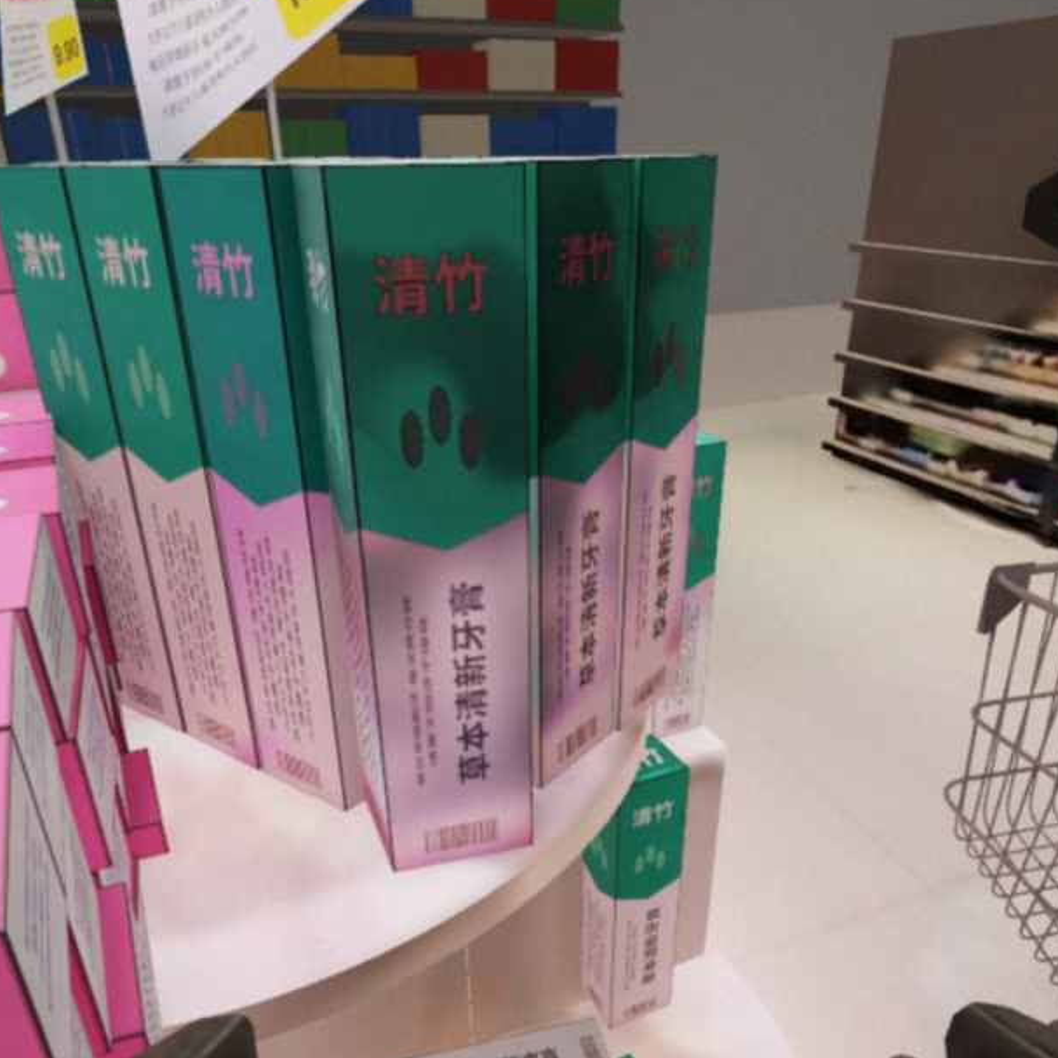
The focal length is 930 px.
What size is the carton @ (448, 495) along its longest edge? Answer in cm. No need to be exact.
22

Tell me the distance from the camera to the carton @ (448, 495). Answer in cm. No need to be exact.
27

